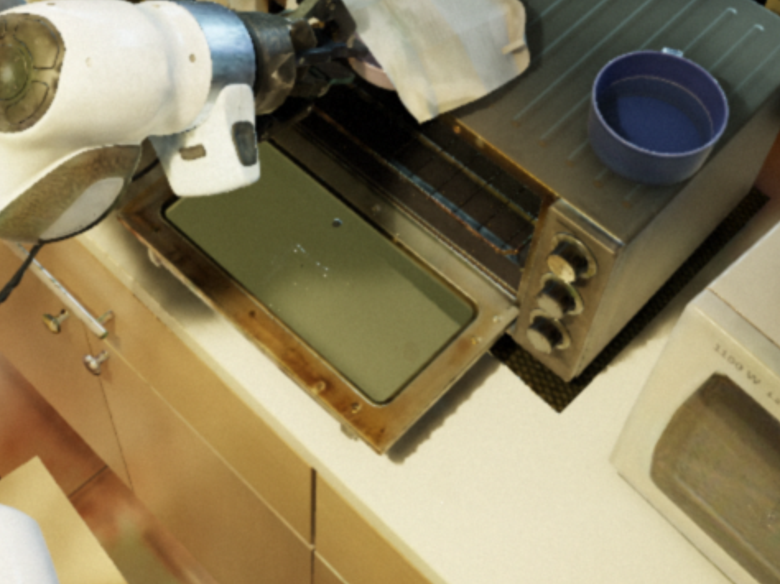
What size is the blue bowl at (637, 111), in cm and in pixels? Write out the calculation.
Physical size ≈ 10.8 cm
Edge pixels: (595, 78), (709, 153)
Size in the image = sqrt((709 - 595)^2 + (153 - 78)^2) = 136 px
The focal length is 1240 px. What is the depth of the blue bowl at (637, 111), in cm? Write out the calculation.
Depth = focal length * physical size / size in the image = 1240 * 10.8 / 136 = 98.5 cm
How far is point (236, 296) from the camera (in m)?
1.131
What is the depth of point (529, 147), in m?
1.012
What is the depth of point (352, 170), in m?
1.215
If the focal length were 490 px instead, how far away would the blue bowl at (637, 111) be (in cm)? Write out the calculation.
Depth = focal length * physical size / size in the image = 490 * 10.8 / 136 = 38.9 cm
